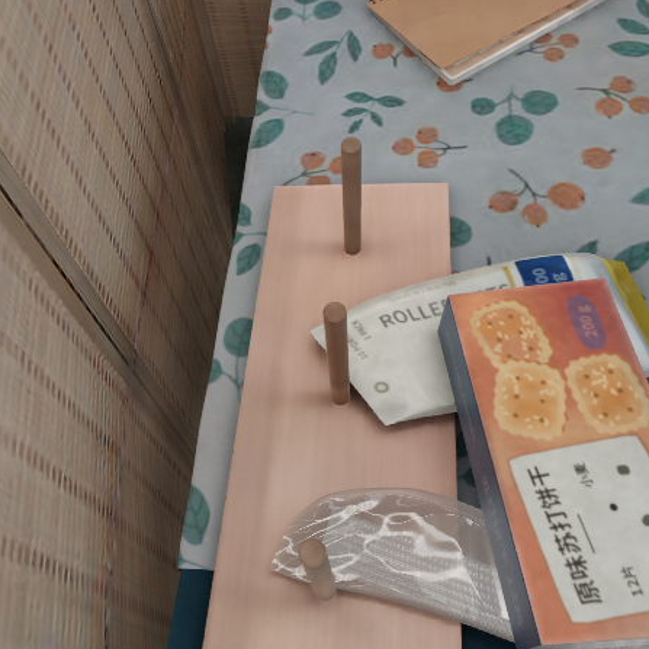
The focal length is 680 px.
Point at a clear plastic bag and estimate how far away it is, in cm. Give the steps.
Pixel: (397, 539)
Edges: (296, 516), (497, 574)
Size in the image = sqrt((497 - 296)^2 + (574 - 516)^2) = 209 px
Actual size: about 12.3 cm
Distance = focal length * actual size / size in the image = 680 * 12.3 / 209 = 40.0 cm
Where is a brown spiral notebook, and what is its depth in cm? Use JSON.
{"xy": [434, 16], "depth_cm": 68.1}
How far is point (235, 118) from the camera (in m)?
1.745
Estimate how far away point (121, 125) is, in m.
0.786
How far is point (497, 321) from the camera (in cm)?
41.8
